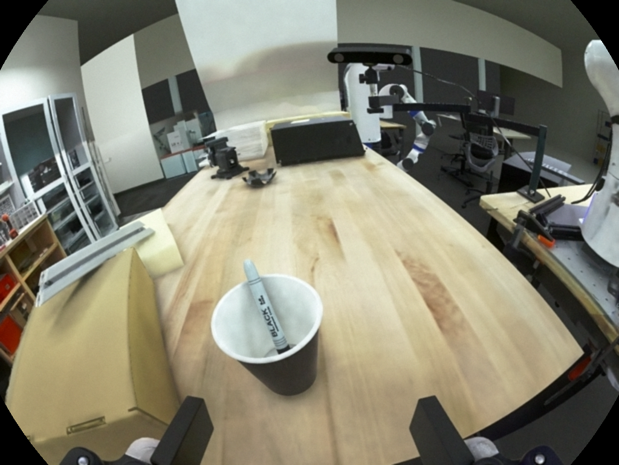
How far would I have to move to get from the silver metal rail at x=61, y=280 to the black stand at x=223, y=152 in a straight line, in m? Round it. Straight line: 0.71m.
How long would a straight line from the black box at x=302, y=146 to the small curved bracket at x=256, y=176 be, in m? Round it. Around 0.21m, point to point.
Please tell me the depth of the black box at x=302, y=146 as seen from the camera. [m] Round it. Roughly 0.85m from the viewpoint.
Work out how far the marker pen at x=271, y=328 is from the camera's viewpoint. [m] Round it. About 0.20m from the camera.
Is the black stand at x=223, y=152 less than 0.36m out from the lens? no
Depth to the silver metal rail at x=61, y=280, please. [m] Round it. Close to 0.21m.
